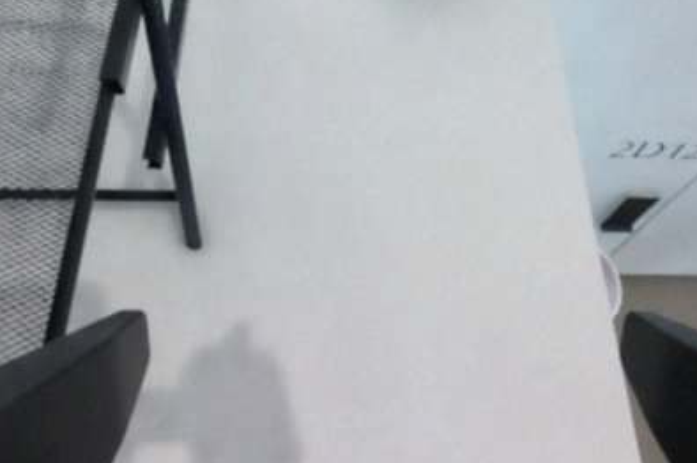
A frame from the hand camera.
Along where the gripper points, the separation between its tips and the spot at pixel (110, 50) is 7 in.
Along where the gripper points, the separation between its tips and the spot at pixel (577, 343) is 9 in.
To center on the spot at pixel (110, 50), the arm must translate left.
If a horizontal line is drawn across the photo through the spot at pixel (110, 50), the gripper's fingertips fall below it.
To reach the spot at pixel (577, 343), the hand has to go right.
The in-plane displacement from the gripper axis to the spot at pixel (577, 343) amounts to 5 in to the right and 5 in down.
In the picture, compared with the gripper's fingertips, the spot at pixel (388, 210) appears higher.
